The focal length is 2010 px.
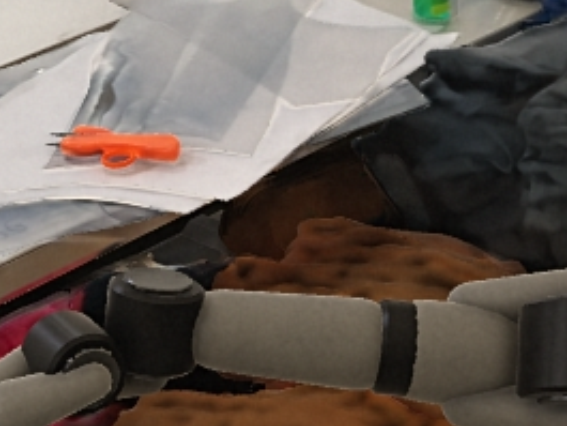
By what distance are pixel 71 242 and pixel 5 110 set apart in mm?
253

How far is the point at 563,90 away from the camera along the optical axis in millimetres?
1694

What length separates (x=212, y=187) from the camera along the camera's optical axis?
1.610 metres

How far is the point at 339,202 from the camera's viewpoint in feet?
6.430

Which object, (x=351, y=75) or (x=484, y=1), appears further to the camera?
(x=484, y=1)

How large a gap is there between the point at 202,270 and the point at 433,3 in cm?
33.3

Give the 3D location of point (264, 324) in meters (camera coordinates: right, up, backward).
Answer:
(-0.013, -0.073, -1.317)

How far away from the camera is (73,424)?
1757 mm

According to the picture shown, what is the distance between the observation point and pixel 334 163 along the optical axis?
205.6 cm

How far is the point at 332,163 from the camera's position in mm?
2055

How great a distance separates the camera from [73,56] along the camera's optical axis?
1.890 metres

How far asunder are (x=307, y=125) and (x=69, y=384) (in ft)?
1.614

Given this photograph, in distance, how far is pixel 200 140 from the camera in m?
1.691

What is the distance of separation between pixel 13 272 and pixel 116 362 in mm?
270

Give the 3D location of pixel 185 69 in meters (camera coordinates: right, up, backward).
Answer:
(-0.090, 0.131, -1.835)
